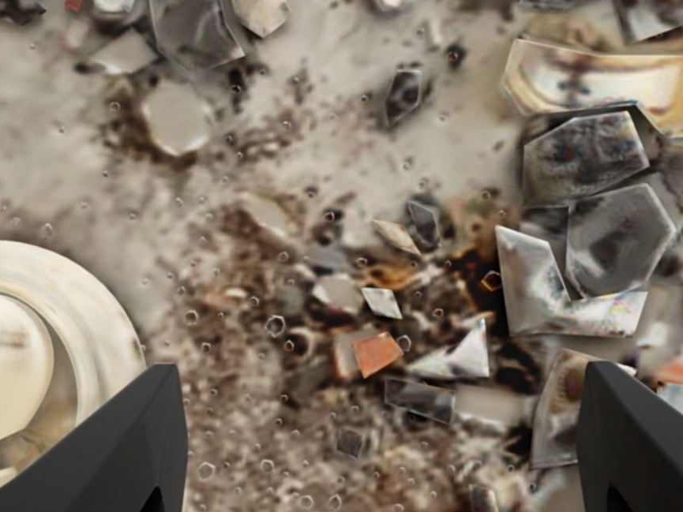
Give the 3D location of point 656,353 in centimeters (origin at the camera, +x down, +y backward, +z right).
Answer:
(2.3, -22.2, 7.3)

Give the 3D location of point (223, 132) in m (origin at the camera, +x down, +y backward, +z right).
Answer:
(-0.030, -0.230, -0.029)

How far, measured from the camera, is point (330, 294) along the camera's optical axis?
22.5cm

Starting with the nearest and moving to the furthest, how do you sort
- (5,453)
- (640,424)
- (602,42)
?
(640,424), (5,453), (602,42)

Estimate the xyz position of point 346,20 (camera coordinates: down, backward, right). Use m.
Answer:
(-0.058, -0.233, 0.001)

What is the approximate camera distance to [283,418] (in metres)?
0.222

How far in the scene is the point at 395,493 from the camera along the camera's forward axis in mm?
219

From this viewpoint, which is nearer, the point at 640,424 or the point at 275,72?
the point at 640,424

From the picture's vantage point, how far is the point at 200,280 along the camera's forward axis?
22.6 centimetres

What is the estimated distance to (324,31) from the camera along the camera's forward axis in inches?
9.15

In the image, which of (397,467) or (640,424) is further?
(397,467)

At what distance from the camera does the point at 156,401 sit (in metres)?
0.103

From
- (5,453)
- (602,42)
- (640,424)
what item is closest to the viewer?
(640,424)

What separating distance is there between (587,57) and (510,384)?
79 millimetres

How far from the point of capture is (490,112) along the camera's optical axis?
229 millimetres

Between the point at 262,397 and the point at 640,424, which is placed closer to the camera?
the point at 640,424

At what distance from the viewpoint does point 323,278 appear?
0.740ft

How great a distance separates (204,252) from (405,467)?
0.223 feet

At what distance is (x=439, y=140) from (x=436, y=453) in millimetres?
73

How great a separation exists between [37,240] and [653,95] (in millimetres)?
149

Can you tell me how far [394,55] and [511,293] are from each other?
6.4 cm

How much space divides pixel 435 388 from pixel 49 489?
14.6 centimetres

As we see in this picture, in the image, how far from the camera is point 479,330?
0.220m
